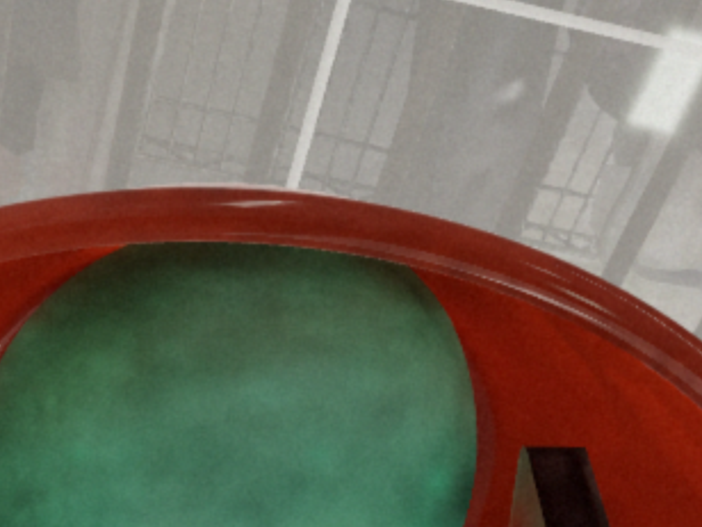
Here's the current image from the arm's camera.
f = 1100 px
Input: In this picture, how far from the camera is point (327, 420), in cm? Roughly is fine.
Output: 12cm
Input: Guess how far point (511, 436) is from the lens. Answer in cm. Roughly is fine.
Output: 18cm
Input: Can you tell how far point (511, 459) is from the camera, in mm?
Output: 184mm
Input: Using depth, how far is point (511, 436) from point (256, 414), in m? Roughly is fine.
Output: 0.08m
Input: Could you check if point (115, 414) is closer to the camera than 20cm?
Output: yep
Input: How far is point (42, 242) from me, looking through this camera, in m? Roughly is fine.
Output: 0.10m
